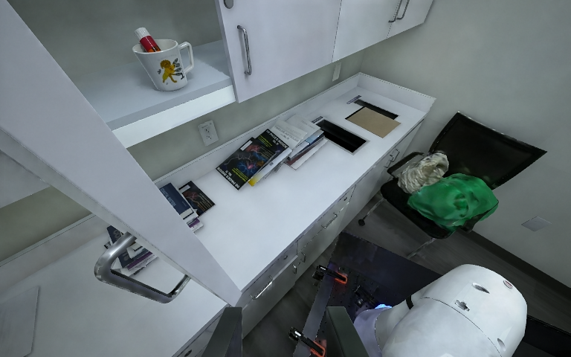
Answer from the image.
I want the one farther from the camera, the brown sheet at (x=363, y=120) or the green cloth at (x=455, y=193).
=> Of the brown sheet at (x=363, y=120) and the green cloth at (x=455, y=193), the more distant from the viewpoint is the brown sheet.
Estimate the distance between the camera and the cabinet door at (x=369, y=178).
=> The estimated depth of the cabinet door at (x=369, y=178) from the camera is 122.7 cm.
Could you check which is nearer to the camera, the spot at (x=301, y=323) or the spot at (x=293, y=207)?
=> In this photo, of the spot at (x=301, y=323) and the spot at (x=293, y=207), the one closer to the camera is the spot at (x=293, y=207).
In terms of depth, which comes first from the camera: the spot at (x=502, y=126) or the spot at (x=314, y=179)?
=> Of the spot at (x=314, y=179) and the spot at (x=502, y=126), the one nearer the lens is the spot at (x=314, y=179).
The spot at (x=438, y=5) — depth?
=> The spot at (x=438, y=5) appears at a camera distance of 111.6 cm.
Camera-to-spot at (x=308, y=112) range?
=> Judging by eye, the spot at (x=308, y=112) is 140.9 cm from the camera.
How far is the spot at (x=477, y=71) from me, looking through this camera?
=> The spot at (x=477, y=71) has a depth from the camera of 114.0 cm.
